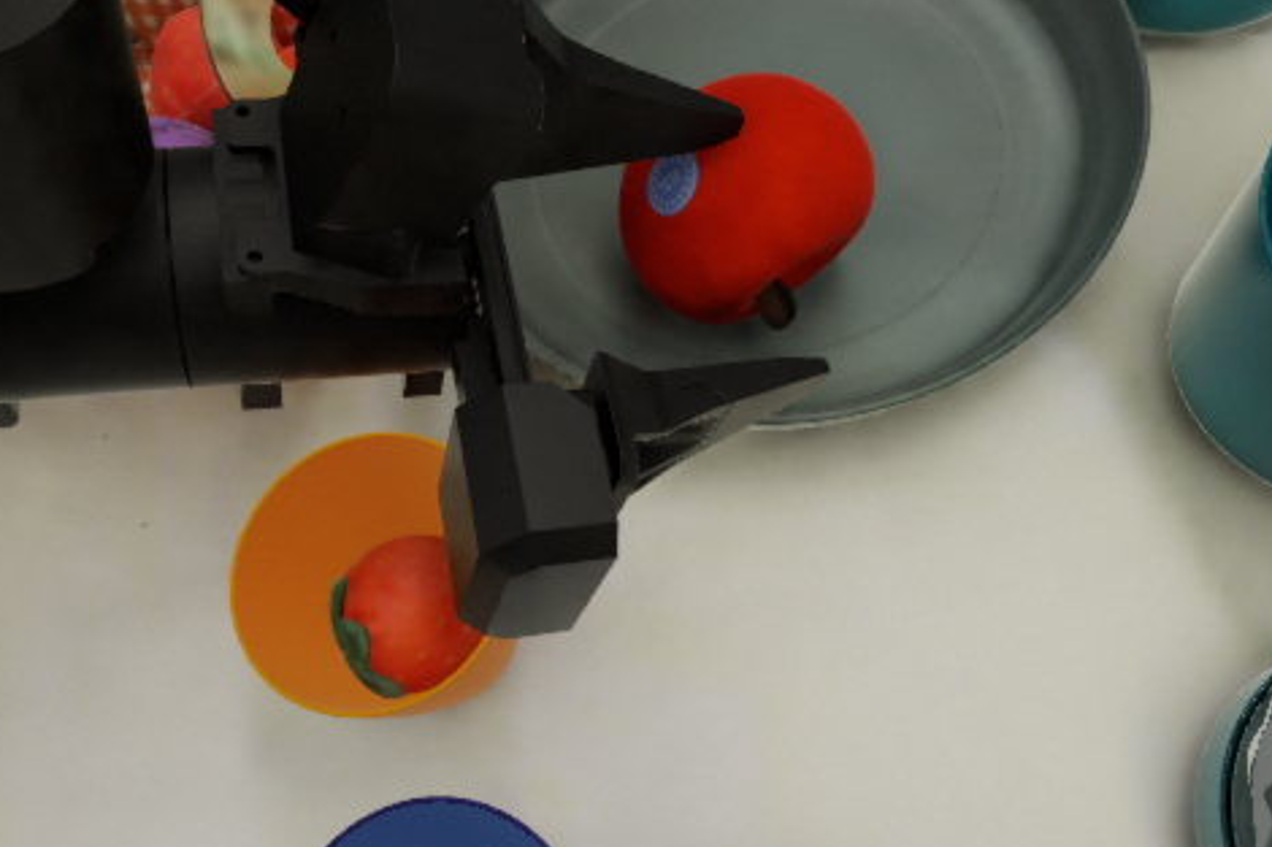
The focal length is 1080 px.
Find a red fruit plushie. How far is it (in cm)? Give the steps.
Location: (710, 228)
Endpoints: (663, 304), (822, 89)
Apparent span = sqrt((822 - 663)^2 + (304 - 89)^2) = 267 px
Real span ≈ 8.1 cm
Depth = focal length * real span / apparent span = 1080 * 8.1 / 267 = 32.8 cm
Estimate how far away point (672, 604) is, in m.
0.352
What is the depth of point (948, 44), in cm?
40.9
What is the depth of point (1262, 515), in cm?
33.5
